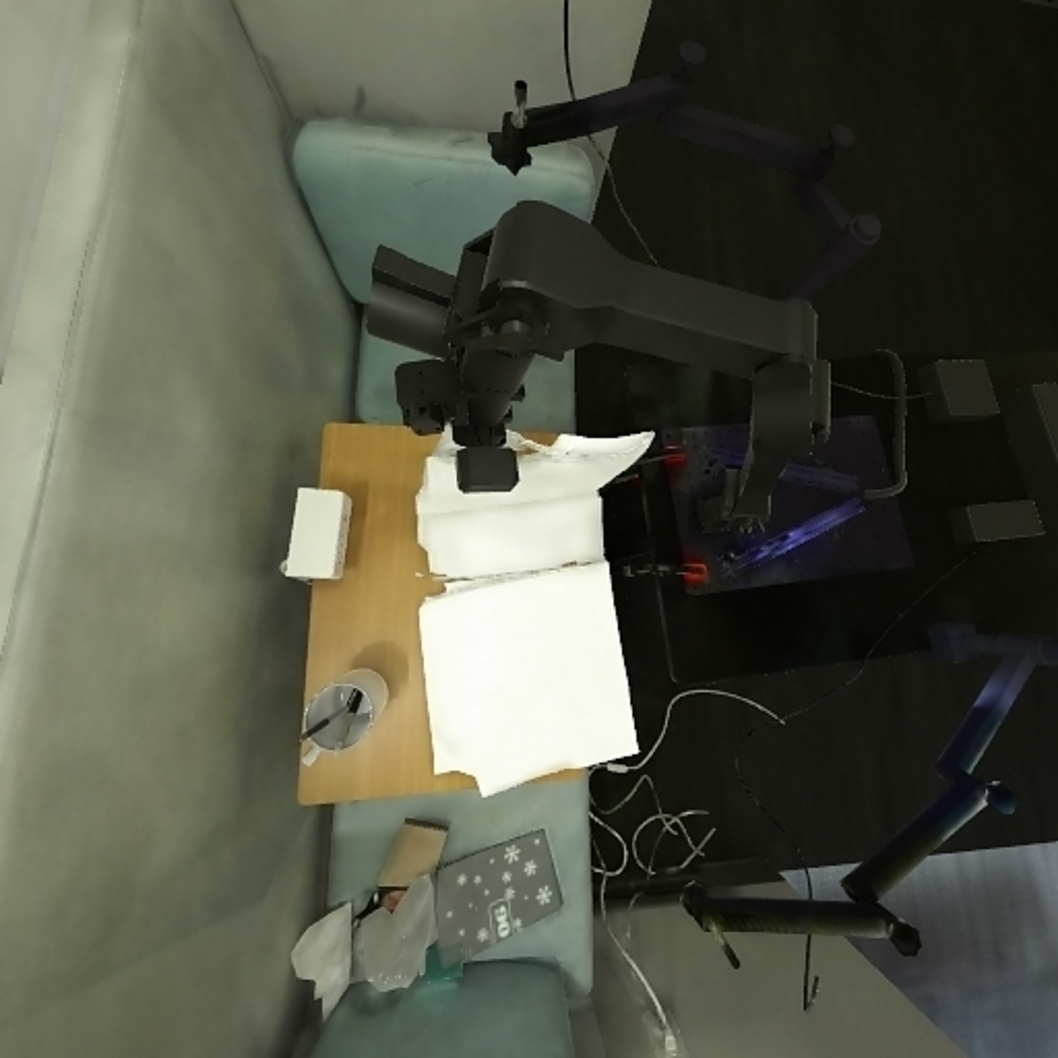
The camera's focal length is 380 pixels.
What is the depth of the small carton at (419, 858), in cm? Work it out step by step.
Actual size ≈ 10.5 cm
Opposite edges: (392, 849), (437, 864)
Size in pixels = sqrt((437 - 392)^2 + (864 - 849)^2) = 47 px
Distance from the camera = focal length * actual size / size in pixels = 380 * 10.5 / 47 = 84.9 cm
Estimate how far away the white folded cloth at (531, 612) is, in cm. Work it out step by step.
Actual size ≈ 36.5 cm
Opposite edges: (419, 608), (615, 616)
Size in pixels = sqrt((615 - 419)^2 + (616 - 608)^2) = 196 px
Distance from the camera = focal length * actual size / size in pixels = 380 * 36.5 / 196 = 70.8 cm
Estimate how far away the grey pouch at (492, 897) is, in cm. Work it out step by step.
Actual size ≈ 26.8 cm
Opposite edges: (438, 919), (555, 872)
Size in pixels = sqrt((555 - 438)^2 + (919 - 872)^2) = 126 px
Distance from the camera = focal length * actual size / size in pixels = 380 * 26.8 / 126 = 80.8 cm
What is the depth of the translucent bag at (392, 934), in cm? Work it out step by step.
Actual size ≈ 14.8 cm
Opposite edges: (361, 939), (437, 928)
Size in pixels = sqrt((437 - 361)^2 + (939 - 928)^2) = 77 px
Distance from the camera = focal length * actual size / size in pixels = 380 * 14.8 / 77 = 73.0 cm
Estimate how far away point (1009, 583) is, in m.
0.74
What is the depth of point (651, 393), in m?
0.72
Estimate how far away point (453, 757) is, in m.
0.63
